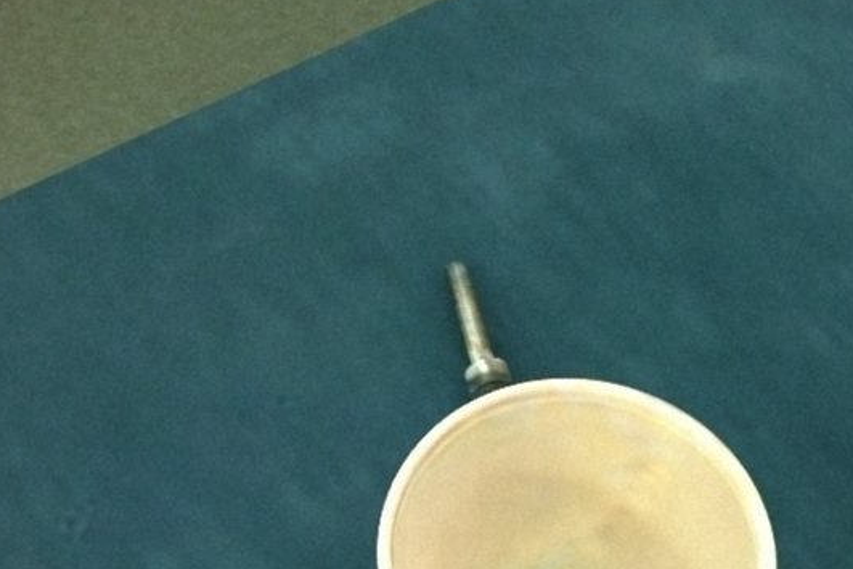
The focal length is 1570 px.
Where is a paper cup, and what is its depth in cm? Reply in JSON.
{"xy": [506, 523], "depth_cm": 34.6}
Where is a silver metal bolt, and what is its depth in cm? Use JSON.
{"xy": [490, 372], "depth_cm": 44.6}
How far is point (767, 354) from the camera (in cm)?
46.7
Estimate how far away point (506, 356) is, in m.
0.464
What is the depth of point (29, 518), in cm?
43.1
